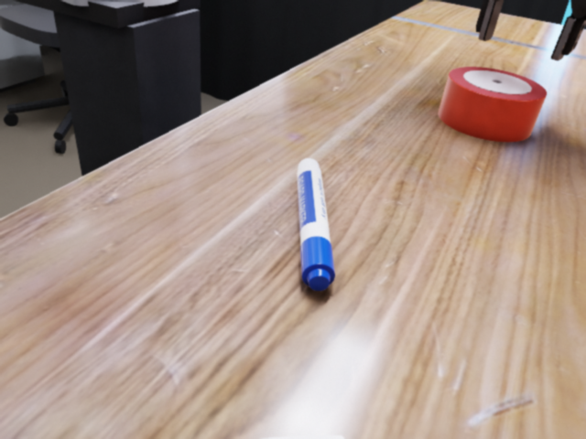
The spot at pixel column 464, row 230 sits 31.6 centimeters from the camera.
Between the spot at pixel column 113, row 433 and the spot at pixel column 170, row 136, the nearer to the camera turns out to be the spot at pixel column 113, row 433.
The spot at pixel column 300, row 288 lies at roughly 25.8 centimeters from the camera.
